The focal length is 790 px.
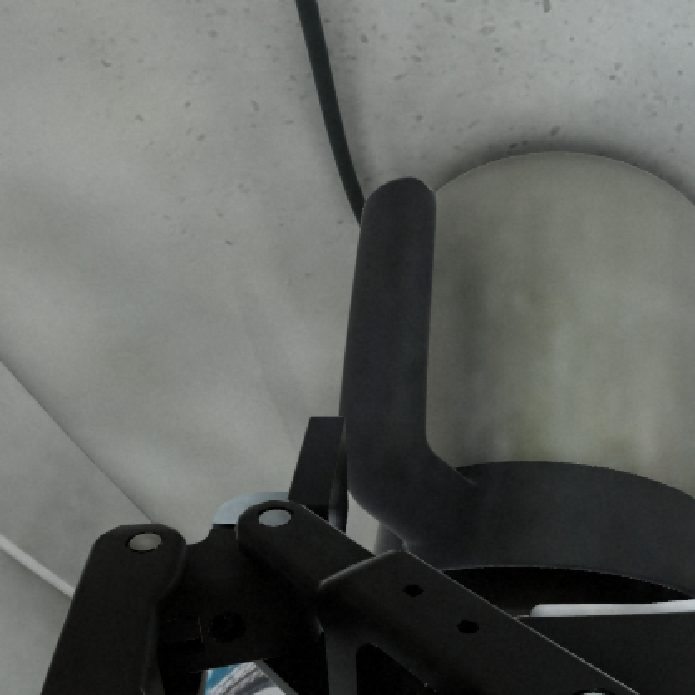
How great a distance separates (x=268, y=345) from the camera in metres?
0.46

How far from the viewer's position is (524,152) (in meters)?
0.31

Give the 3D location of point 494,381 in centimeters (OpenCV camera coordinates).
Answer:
(4.8, 1.1, 25.1)

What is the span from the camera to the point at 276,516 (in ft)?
0.36

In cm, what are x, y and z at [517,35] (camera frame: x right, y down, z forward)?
(5.9, -11.5, 26.7)

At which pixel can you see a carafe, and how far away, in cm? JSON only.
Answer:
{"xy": [531, 429], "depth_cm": 23.7}

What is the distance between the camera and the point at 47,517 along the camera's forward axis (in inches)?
22.38

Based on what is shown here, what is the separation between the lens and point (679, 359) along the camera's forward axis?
0.824 feet

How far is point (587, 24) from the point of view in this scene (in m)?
0.26

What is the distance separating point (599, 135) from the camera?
0.29 metres

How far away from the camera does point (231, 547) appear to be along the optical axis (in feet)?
0.37

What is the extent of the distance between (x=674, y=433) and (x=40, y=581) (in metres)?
0.52
